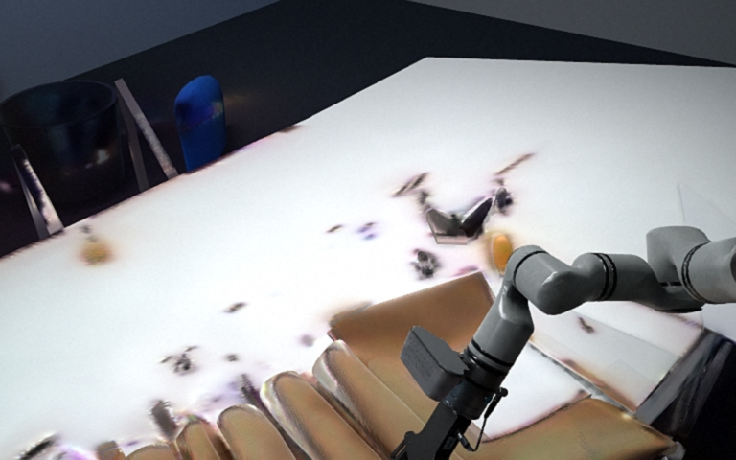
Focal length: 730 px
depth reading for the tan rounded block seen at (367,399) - 1.17 m.
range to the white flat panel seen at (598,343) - 1.36 m.
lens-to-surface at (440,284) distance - 1.46 m.
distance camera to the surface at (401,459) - 0.97 m.
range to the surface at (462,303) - 1.44 m.
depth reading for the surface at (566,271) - 0.81 m.
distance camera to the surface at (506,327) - 0.84 m.
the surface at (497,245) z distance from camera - 1.58 m.
